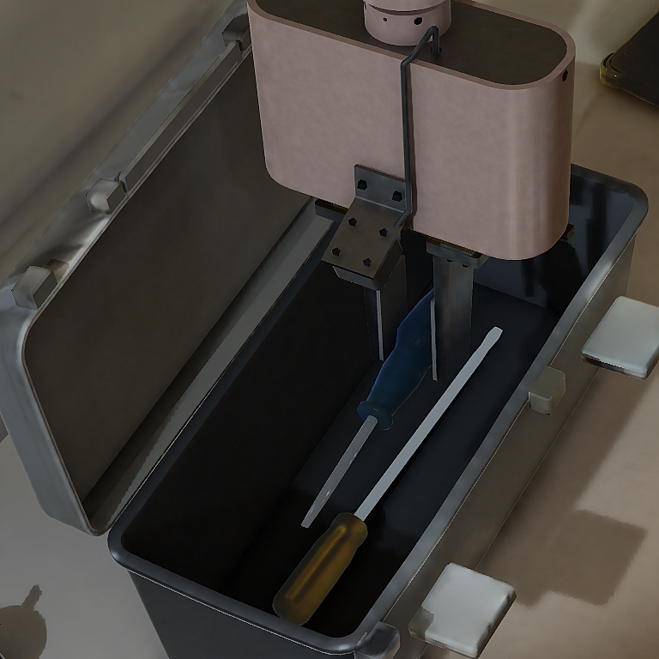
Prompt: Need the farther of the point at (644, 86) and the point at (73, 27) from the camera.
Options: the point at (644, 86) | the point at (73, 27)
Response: the point at (644, 86)

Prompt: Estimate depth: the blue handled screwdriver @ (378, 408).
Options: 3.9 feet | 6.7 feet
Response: 3.9 feet

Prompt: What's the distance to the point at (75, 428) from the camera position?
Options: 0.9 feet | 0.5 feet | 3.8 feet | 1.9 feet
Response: 3.8 feet

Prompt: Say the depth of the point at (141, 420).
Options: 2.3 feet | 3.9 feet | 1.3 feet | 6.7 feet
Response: 3.9 feet

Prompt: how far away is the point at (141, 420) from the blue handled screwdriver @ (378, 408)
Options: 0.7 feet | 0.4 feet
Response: 0.4 feet

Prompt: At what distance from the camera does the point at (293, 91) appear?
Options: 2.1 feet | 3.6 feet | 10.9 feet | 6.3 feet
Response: 3.6 feet

